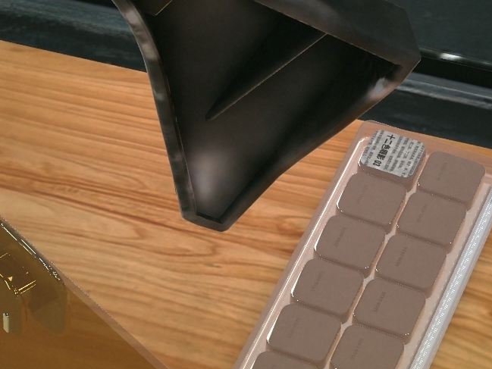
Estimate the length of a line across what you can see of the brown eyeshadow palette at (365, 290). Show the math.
Physical size: about 5.4 cm
Edges: (291, 257), (448, 327)
Size in pixels = sqrt((448 - 291)^2 + (327 - 257)^2) = 172 px
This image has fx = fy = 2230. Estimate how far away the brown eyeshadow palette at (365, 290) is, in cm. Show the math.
Depth = focal length * physical size / size in pixels = 2230 * 5.4 / 172 = 70.0 cm
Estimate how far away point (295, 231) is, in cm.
72.5
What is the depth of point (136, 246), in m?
0.716
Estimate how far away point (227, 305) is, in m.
0.701
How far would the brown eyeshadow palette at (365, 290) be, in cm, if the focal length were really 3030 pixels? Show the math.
Depth = focal length * physical size / size in pixels = 3030 * 5.4 / 172 = 95.1 cm
